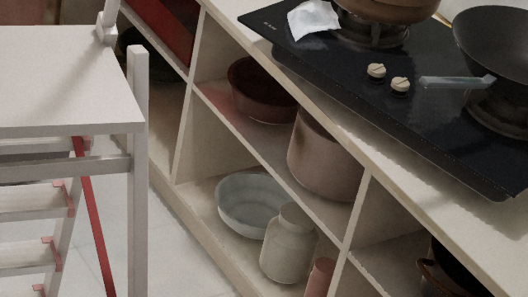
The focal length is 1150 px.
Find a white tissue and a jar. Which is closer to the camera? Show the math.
White tissue: at (321, 16), depth ≈ 251.3 cm
Jar: at (280, 266), depth ≈ 290.9 cm
Compare the depths: 251.3 < 290.9
Closer to the camera: white tissue
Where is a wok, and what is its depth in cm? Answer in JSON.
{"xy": [496, 30], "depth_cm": 242.0}
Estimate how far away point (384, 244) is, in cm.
260.9
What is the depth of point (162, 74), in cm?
354.4
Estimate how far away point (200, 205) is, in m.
3.149
